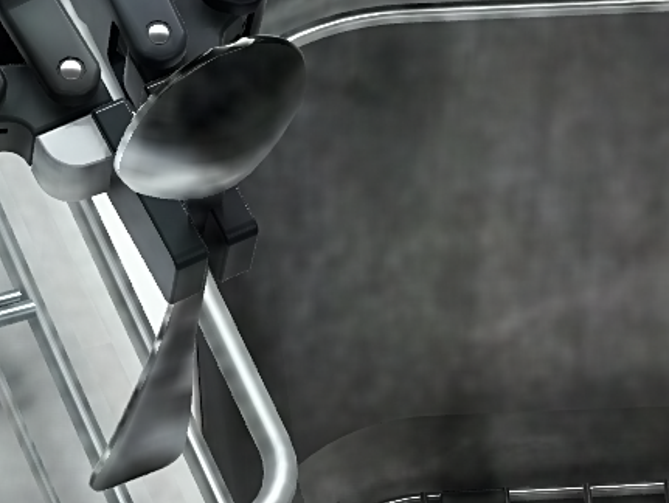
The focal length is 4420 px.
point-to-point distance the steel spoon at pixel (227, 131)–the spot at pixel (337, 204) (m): 0.56
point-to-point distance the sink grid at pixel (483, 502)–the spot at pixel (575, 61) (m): 0.18
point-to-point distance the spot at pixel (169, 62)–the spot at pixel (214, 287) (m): 0.19
